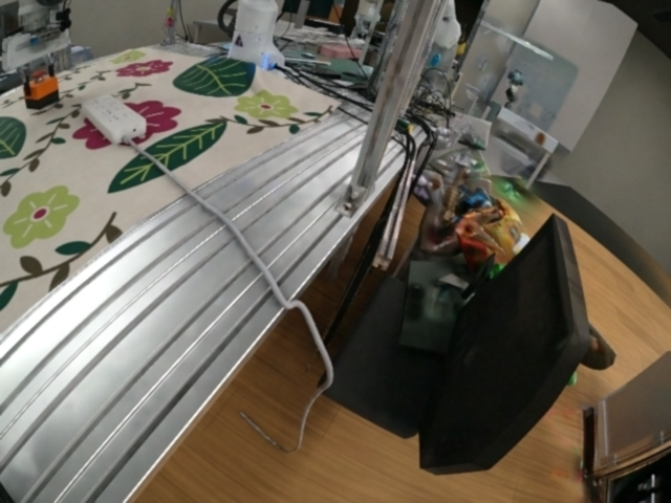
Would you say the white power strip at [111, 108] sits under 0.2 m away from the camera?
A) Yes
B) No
B
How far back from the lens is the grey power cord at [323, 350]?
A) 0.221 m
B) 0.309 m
B
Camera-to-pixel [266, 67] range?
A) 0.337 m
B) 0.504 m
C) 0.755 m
C
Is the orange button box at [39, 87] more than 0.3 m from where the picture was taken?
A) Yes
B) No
A
